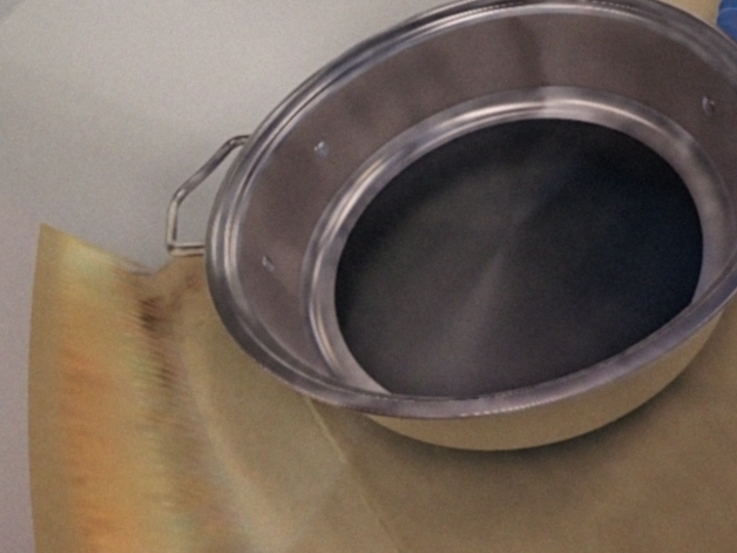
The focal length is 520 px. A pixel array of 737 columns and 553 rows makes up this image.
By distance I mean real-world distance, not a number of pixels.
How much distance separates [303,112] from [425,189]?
33 mm

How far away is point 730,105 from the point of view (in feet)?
0.224

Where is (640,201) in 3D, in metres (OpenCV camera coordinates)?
(0.052, -0.015, 0.091)

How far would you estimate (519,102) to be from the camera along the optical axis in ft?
0.398

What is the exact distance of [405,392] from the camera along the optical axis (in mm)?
89

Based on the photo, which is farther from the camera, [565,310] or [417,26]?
[417,26]

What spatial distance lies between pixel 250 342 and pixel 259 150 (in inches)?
2.08

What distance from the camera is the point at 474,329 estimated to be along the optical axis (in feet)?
0.296

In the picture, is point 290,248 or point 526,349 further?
point 290,248

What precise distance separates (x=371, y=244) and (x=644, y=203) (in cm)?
5.8

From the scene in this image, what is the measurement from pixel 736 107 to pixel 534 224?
45 mm

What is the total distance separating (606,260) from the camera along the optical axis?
8.7 cm

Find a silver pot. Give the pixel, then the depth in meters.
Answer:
(419, 210), 0.115 meters

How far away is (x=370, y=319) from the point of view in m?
0.102

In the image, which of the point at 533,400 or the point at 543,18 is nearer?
the point at 533,400

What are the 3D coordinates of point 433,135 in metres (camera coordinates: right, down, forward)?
(0.016, -0.036, 0.129)

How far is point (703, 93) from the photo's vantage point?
7.7 cm

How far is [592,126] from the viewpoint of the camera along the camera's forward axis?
0.108 m
